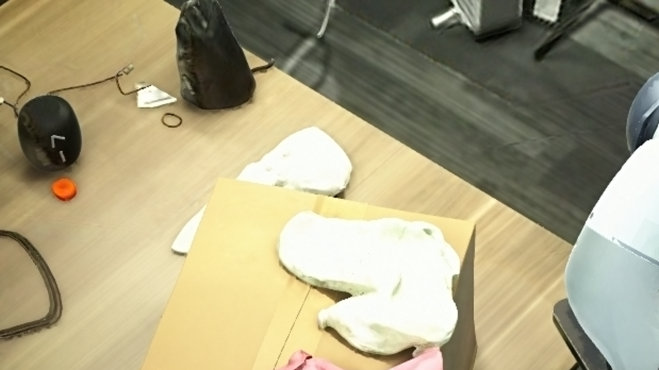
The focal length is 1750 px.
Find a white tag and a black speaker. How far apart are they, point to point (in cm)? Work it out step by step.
White tag: pixel (153, 95), depth: about 283.4 cm
Black speaker: pixel (58, 121), depth: about 266.1 cm
Difference across the image: about 13.2 cm
Depth difference = 283.4 - 266.1 = 17.3 cm
Straight-line distance = sqrt(difference across the image^2 + depth difference^2) = sqrt(13.2^2 + 17.3^2) = 21.8 cm
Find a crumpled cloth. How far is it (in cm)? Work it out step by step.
Position in the image: (356, 258)
Edges: (362, 350), (371, 221)
Span in pixels = sqrt((371 - 362)^2 + (350 - 221)^2) = 129 px
True span: about 17.1 cm
Depth = focal length * true span / span in pixels = 1750 * 17.1 / 129 = 232.0 cm
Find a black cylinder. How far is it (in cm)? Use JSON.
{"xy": [201, 61], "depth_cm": 273.7}
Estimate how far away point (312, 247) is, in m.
2.24
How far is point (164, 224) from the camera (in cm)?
265.5
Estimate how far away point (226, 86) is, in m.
2.79
